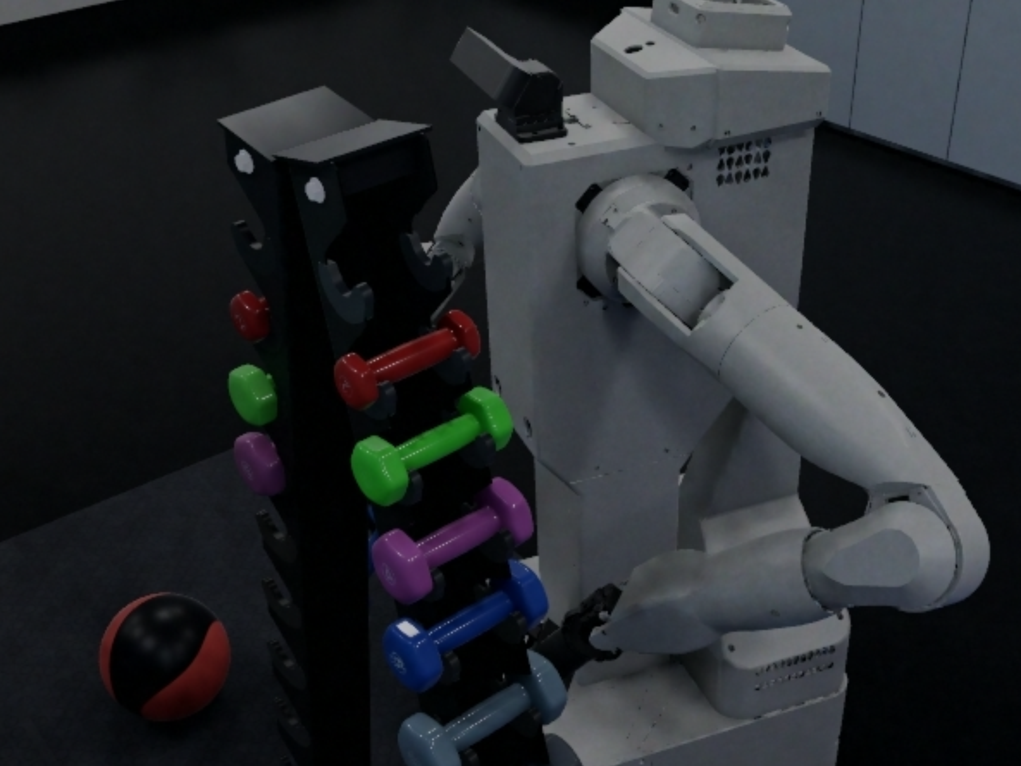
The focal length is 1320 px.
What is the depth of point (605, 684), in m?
2.047
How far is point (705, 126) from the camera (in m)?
1.541
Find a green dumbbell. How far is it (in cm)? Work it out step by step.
Location: (374, 458)
Edges: (356, 482), (505, 407)
Apparent size = √((505 − 356)² + (482 − 407)²) = 167 px
Actual size ≈ 16.3 cm
Distance from the camera = focal length × actual size ÷ apparent size = 1320 × 16.3 ÷ 167 = 128.8 cm
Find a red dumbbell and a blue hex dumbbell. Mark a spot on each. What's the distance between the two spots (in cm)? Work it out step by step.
Red dumbbell: at (362, 395), depth ≈ 119.7 cm
Blue hex dumbbell: at (522, 596), depth ≈ 137.2 cm
Offset across the image ≈ 24.6 cm
Depth offset = 137.2 − 119.7 = 17.5 cm
Distance = √(offset across the image² + depth offset²) = √(24.6² + 17.5²) = 30.2 cm
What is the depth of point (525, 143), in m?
1.559
